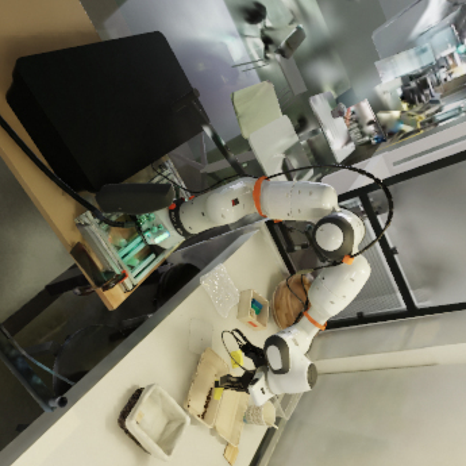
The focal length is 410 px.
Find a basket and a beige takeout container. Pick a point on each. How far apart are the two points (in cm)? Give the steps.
Basket: pixel (149, 432), depth ≈ 123.4 cm
Beige takeout container: pixel (218, 411), depth ≈ 143.2 cm
Difference in the image plane ≈ 20.5 cm
Depth difference = 143.2 − 123.4 = 19.8 cm
Straight-line distance = √(difference in the image plane² + depth difference²) = √(20.5² + 19.8²) = 28.5 cm
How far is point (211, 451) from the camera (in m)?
1.414
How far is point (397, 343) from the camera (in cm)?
179.9
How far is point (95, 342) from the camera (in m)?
1.577
